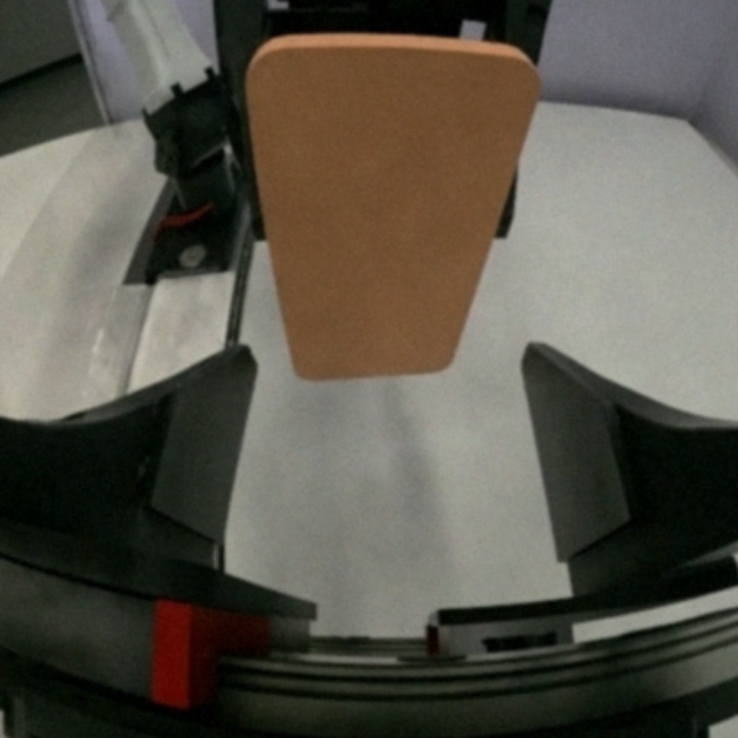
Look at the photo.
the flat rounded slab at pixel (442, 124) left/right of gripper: right
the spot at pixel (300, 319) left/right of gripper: left
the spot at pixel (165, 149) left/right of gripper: left
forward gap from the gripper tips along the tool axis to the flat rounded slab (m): 0.03
